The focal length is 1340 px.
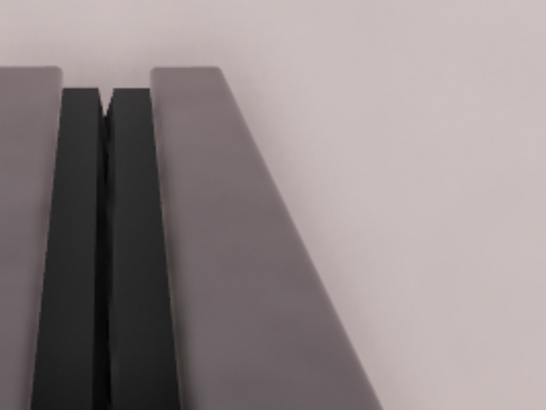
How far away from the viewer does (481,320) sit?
76 mm

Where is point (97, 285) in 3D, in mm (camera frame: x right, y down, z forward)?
(-7, 3, 51)

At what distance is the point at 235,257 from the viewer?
0.051 m

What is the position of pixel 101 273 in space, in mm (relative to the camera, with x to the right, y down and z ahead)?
(-7, 3, 53)

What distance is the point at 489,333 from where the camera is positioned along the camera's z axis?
0.076 metres

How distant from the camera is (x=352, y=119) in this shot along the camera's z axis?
0.078 meters

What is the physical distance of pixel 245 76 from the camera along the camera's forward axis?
0.080 m

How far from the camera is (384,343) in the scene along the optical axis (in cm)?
7.8

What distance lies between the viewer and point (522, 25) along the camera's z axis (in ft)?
0.240

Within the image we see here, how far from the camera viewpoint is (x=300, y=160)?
0.260 ft

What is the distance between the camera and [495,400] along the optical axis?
0.076 m

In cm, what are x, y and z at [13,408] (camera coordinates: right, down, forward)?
(-0.8, 0.6, 4.0)
